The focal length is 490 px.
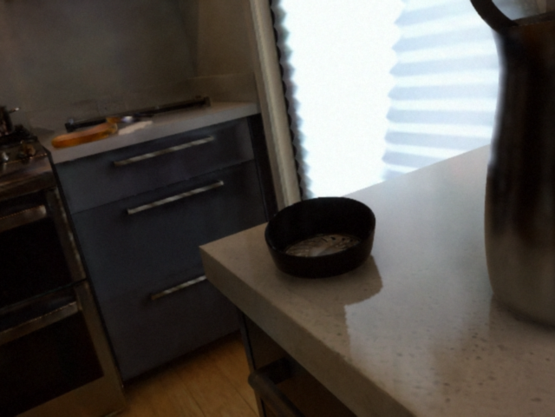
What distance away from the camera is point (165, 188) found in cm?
159.4

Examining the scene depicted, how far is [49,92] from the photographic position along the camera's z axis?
6.325ft

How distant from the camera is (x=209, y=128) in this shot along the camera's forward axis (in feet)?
5.366

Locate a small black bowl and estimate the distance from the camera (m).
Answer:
(318, 218), 0.439 m

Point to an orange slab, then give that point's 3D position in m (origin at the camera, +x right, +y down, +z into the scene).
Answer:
(110, 129), at (-0.526, -0.250, 1.528)

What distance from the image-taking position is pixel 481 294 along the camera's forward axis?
31.8cm

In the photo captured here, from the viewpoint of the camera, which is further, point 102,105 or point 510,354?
point 102,105

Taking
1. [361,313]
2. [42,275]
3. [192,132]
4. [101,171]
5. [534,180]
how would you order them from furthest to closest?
1. [192,132]
2. [101,171]
3. [42,275]
4. [361,313]
5. [534,180]

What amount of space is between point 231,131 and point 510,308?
4.773ft

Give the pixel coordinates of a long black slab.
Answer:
(179, 104)

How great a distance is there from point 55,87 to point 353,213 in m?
1.853

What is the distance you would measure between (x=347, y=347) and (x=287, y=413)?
0.091 metres

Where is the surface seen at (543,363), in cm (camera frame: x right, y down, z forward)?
(13.2, 7.7, 25.0)

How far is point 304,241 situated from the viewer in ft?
1.417

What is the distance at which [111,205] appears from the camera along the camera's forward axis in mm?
1514

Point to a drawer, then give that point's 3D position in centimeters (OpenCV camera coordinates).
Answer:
[97,182], at (-55.0, -8.1, 147.9)

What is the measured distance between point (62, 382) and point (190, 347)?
445 millimetres

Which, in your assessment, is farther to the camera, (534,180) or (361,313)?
(361,313)

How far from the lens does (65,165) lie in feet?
4.668

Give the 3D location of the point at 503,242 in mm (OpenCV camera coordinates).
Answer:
(125, 19, 278)

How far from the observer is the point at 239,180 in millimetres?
1732
